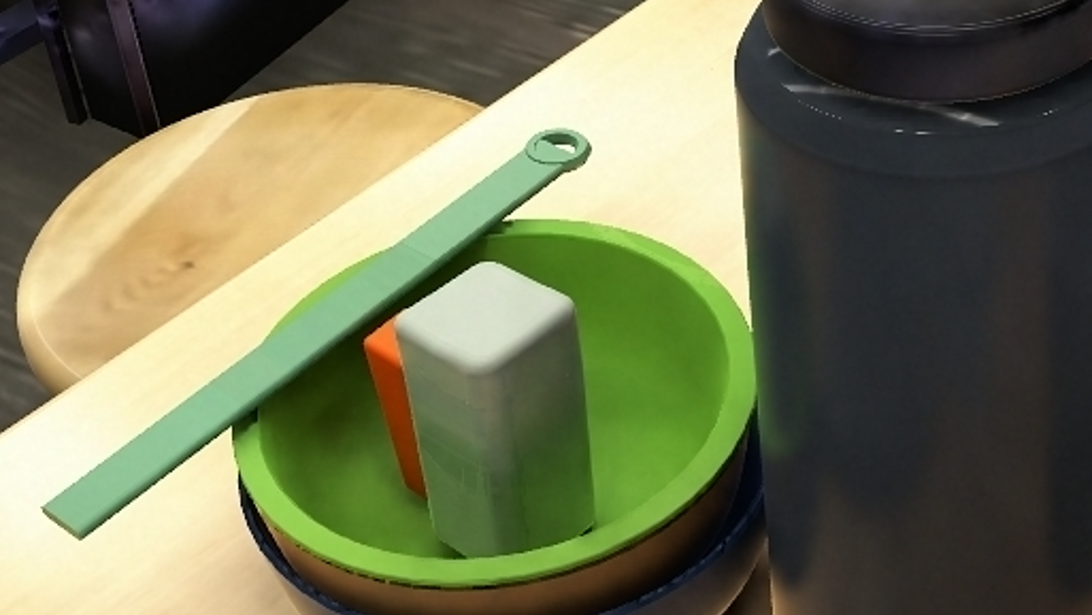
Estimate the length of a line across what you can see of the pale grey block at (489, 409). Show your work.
True span: about 4.6 cm
Endpoints: (413, 425), (584, 391)
Span in pixels = sqrt((584 - 413)^2 + (425 - 391)^2) = 174 px
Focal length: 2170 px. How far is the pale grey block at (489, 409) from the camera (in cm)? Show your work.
Distance from the camera = focal length * true span / span in pixels = 2170 * 4.6 / 174 = 57.4 cm
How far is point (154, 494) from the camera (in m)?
0.663
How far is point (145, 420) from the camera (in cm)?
69.2
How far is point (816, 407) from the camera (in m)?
0.492
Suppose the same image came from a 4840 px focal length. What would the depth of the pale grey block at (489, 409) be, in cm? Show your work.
Distance from the camera = focal length * true span / span in pixels = 4840 * 4.6 / 174 = 128.0 cm
